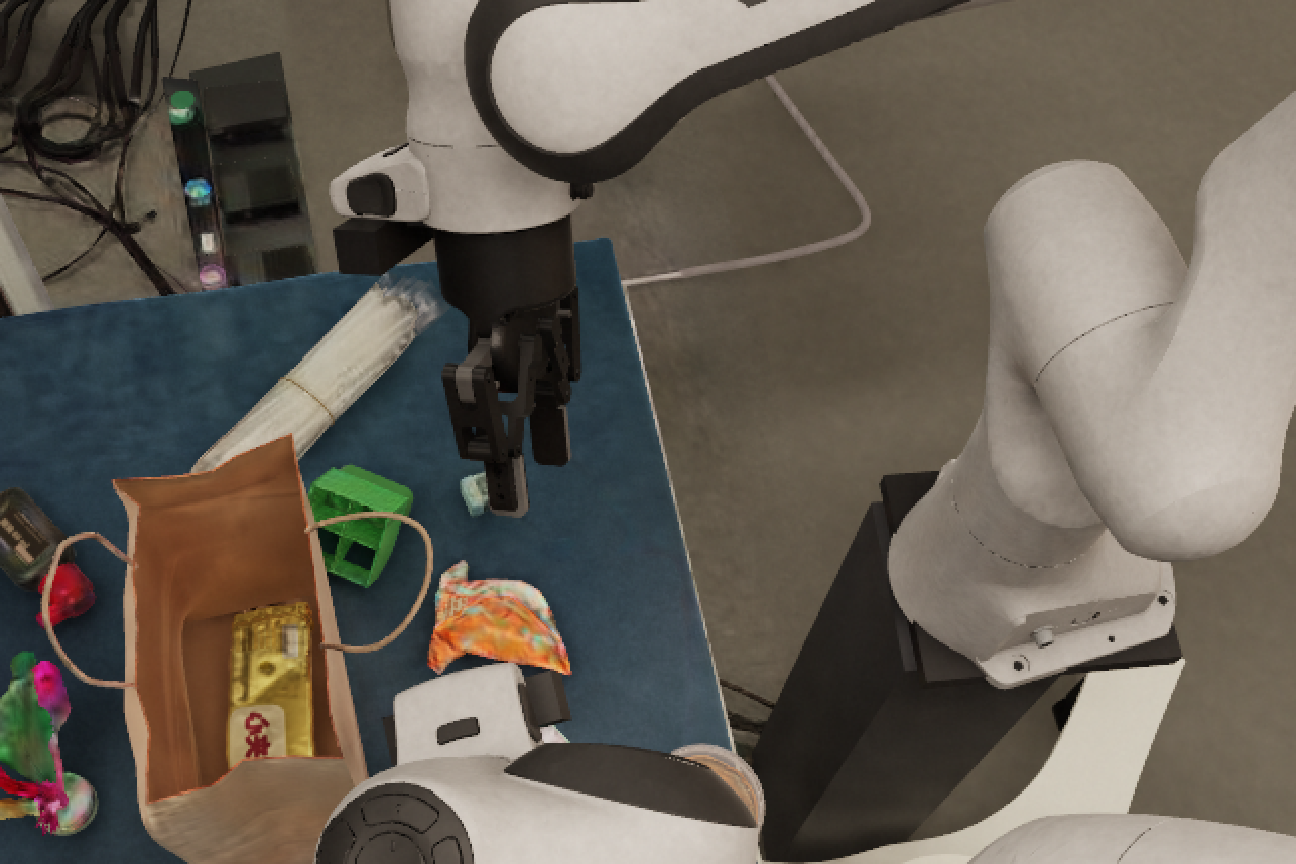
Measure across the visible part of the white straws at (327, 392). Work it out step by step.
True span ≈ 5.0 cm
Edge pixels: (298, 363), (345, 410)
Apparent span = √((345 − 298)² + (410 − 363)²) = 66 px
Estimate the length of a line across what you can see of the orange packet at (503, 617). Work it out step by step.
True span ≈ 8.4 cm
Edge pixels: (437, 617), (553, 617)
Apparent span = 553 − 437 = 116 px
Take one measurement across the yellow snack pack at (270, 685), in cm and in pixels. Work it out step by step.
True span ≈ 5.6 cm
Edge pixels: (228, 687), (312, 685)
Apparent span = √((312 − 228)² + (687 − 685)²) = 84 px
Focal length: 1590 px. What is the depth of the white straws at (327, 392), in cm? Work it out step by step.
Depth = focal length × true span ÷ apparent span = 1590 × 5.0 ÷ 66 = 120.5 cm
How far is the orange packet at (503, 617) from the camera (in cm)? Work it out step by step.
Depth = focal length × true span ÷ apparent span = 1590 × 8.4 ÷ 116 = 115.1 cm
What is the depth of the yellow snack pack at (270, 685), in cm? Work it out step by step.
Depth = focal length × true span ÷ apparent span = 1590 × 5.6 ÷ 84 = 106.0 cm
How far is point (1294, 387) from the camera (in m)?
0.859
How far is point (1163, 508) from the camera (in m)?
0.858
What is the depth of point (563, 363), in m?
0.917
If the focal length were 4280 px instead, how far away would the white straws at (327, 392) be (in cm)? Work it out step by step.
Depth = focal length × true span ÷ apparent span = 4280 × 5.0 ÷ 66 = 324.2 cm
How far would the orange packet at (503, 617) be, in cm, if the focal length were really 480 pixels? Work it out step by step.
Depth = focal length × true span ÷ apparent span = 480 × 8.4 ÷ 116 = 34.8 cm
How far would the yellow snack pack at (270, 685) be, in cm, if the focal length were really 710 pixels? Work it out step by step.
Depth = focal length × true span ÷ apparent span = 710 × 5.6 ÷ 84 = 47.3 cm
